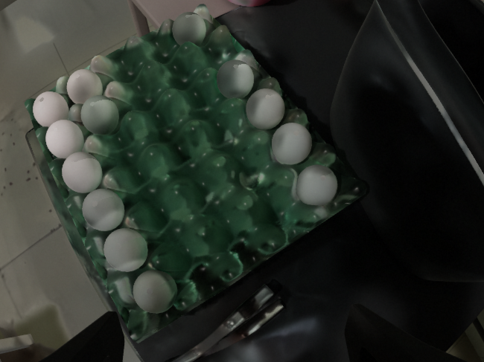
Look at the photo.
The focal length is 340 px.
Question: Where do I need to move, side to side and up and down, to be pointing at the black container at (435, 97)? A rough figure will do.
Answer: 17 cm to the right; 6 cm up

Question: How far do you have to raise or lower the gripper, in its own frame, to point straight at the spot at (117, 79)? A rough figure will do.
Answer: 5 cm up

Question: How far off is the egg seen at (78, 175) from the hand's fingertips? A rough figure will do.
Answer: approximately 27 cm

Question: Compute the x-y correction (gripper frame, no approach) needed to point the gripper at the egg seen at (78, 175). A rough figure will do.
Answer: 15 cm to the left; 3 cm down

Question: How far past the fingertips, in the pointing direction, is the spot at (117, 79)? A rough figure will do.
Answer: approximately 35 cm

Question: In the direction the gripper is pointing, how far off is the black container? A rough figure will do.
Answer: approximately 16 cm

